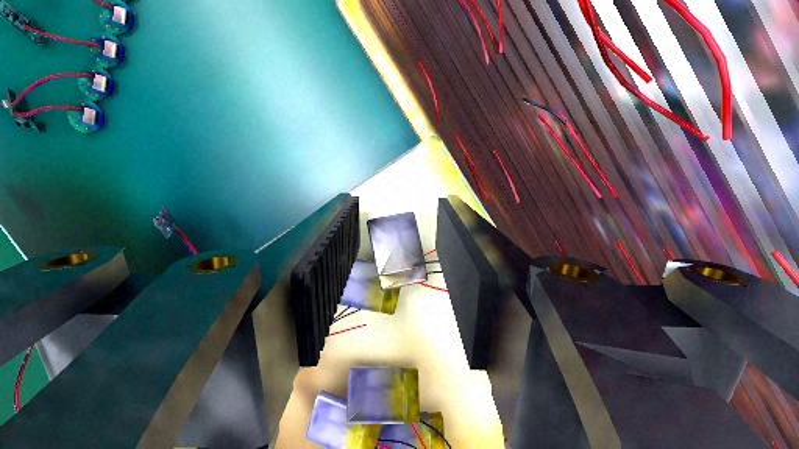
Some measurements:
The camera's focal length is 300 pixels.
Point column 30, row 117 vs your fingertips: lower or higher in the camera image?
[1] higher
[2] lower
1
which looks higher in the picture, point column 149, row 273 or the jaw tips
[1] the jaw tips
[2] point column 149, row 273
1
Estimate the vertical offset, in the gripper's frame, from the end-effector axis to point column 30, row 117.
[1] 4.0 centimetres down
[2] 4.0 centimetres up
2
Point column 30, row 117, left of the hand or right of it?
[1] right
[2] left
2
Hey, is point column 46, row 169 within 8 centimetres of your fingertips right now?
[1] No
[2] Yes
1
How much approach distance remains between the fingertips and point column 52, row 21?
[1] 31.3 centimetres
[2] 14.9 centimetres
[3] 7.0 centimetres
3
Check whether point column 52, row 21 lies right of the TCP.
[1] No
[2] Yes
1
